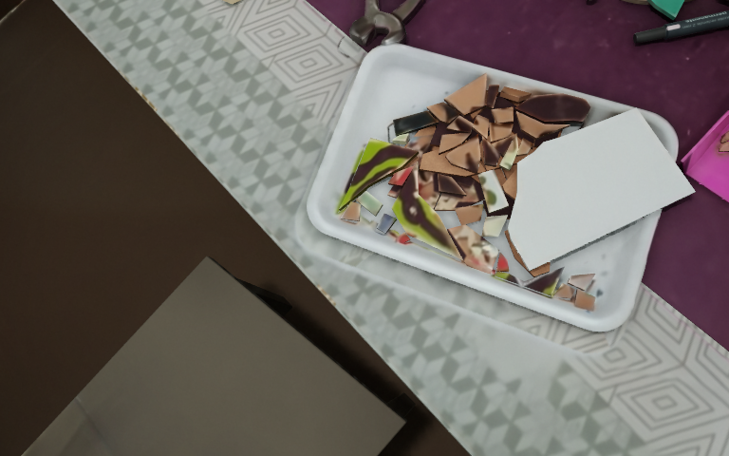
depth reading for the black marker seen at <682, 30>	51cm.
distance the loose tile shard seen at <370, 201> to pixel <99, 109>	123cm.
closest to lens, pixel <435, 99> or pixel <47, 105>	Pixel <435, 99>.
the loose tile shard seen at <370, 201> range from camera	52cm.
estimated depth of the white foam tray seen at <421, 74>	55cm.
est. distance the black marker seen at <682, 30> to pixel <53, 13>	163cm.
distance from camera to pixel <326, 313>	127cm.
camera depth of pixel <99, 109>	149cm.
